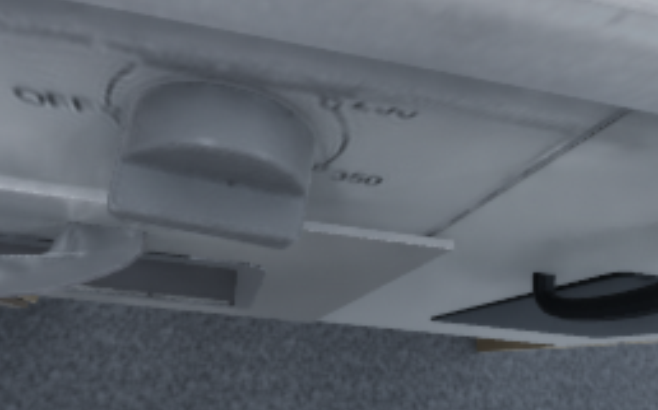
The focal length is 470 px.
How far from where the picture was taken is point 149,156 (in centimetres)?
8.7

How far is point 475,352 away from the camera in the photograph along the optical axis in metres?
0.699

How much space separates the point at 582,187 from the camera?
117mm

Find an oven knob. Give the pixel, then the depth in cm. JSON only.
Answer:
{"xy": [182, 131], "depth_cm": 8.2}

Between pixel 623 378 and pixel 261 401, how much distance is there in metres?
0.540

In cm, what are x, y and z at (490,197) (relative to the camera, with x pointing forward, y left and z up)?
(13.0, -4.5, 0.3)

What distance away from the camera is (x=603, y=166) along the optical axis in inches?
4.17

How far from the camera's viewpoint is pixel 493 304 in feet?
0.933

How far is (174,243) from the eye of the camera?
0.193 m

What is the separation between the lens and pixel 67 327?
606 millimetres

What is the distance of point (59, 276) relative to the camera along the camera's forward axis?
0.168 m

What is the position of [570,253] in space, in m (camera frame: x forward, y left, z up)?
(0.175, -0.088, -0.016)
